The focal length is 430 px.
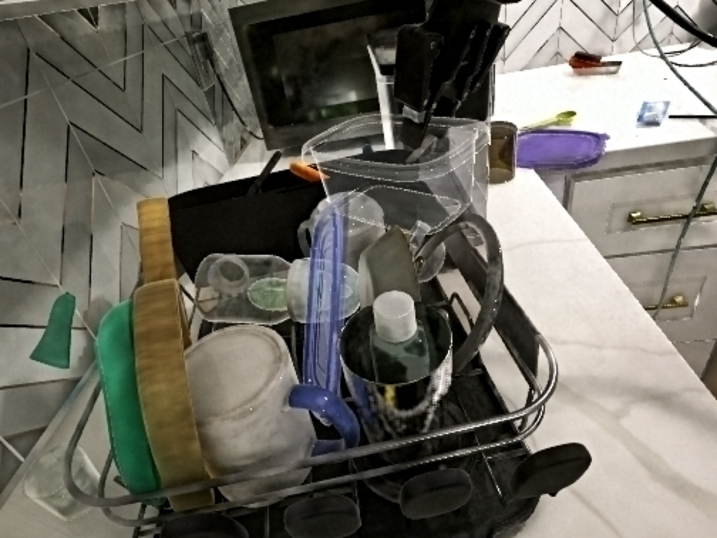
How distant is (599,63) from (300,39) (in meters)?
0.815

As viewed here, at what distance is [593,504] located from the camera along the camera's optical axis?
1.066 feet

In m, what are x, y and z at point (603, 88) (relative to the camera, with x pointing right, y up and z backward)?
(0.593, 0.440, -1.066)

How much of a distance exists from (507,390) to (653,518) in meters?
0.132

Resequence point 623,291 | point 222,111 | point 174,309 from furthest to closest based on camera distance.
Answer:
point 222,111, point 623,291, point 174,309

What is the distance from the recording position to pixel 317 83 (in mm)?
925

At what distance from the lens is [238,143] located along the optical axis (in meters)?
1.101

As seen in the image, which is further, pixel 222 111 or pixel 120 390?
pixel 222 111

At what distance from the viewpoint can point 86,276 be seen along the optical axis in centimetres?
51.9

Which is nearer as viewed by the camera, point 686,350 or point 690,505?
point 690,505

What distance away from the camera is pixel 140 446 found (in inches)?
9.01

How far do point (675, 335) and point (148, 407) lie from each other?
3.973 feet

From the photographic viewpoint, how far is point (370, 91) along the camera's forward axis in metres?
0.934

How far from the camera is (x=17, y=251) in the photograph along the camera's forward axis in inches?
16.79

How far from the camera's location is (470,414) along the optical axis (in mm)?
390

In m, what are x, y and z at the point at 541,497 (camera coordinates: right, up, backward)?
(0.135, -0.170, -0.333)

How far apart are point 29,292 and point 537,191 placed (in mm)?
708

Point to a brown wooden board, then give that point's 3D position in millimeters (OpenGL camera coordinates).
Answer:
(167, 366), at (-101, -51, -220)
